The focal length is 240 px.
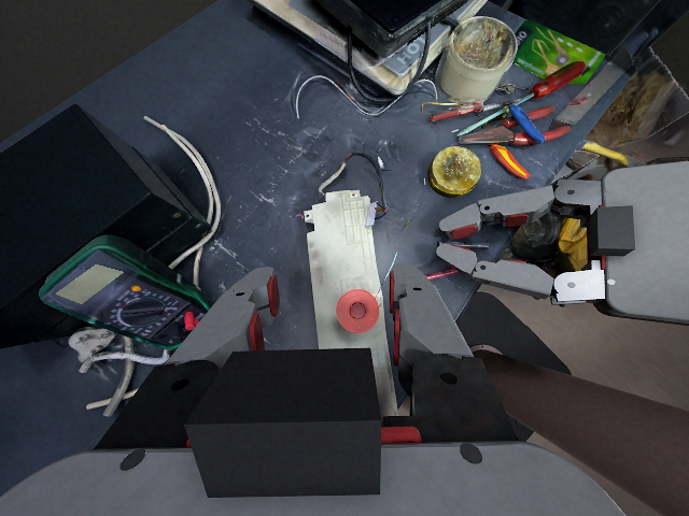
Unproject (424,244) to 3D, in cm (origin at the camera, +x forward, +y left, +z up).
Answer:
(34.8, -11.7, 2.0)

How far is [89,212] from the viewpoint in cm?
22.1

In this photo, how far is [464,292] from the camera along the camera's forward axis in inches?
13.14

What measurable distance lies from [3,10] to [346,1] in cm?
129.4

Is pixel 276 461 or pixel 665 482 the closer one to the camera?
pixel 276 461

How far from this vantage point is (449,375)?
9.0cm

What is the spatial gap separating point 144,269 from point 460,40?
511 mm

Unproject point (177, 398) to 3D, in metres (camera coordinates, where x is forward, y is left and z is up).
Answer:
(0.084, 0.059, -0.050)

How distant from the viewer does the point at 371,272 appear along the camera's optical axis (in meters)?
0.32

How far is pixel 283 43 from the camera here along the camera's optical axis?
1.400 feet

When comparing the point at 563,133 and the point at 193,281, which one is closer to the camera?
the point at 193,281

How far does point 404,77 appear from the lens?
348 millimetres

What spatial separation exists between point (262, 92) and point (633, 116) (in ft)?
3.83

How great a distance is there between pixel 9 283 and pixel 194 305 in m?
0.14

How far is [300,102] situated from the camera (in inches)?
15.77

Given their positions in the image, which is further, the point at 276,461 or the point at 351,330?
the point at 351,330

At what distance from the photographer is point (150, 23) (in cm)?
101.0
